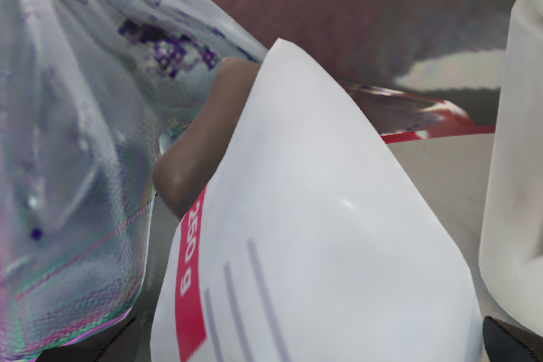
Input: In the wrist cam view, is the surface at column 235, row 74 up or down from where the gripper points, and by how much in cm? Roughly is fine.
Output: up 6
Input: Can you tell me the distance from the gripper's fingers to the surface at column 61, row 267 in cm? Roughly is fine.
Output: 8
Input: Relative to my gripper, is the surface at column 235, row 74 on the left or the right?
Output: left
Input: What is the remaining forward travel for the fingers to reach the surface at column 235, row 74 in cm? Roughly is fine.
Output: 4
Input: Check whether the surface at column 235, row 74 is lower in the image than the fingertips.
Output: no
